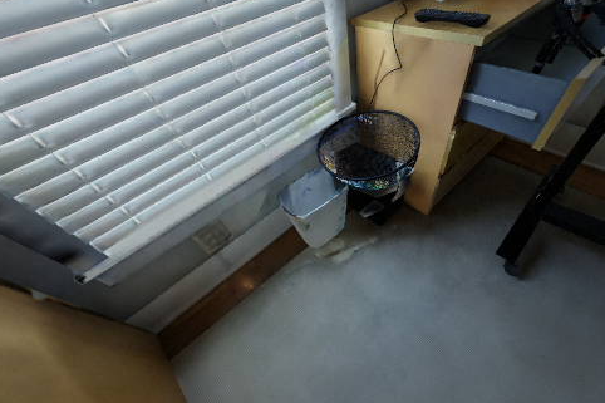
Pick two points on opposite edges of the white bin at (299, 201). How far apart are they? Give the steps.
Physical span ≈ 32.3 cm
Edges: (300, 177), (340, 231)
Apparent span = √((340 − 300)² + (231 − 177)²) = 67 px
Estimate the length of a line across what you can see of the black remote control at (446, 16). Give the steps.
Physical span ≈ 21.1 cm
Edges: (414, 13), (488, 21)
Apparent span = √((488 − 414)² + (21 − 13)²) = 74 px
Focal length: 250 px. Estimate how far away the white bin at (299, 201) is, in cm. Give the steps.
Depth = focal length × physical span / apparent span = 250 × 32.3 / 67 = 120.5 cm
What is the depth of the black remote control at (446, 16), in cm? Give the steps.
Depth = focal length × physical span / apparent span = 250 × 21.1 / 74 = 71.3 cm
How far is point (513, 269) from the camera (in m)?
0.97
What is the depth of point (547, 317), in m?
0.90
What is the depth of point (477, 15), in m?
0.67
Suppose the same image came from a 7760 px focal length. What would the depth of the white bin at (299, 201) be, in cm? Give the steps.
Depth = focal length × physical span / apparent span = 7760 × 32.3 / 67 = 3741.0 cm
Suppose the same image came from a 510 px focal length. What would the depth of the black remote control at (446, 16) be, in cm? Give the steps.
Depth = focal length × physical span / apparent span = 510 × 21.1 / 74 = 145.4 cm
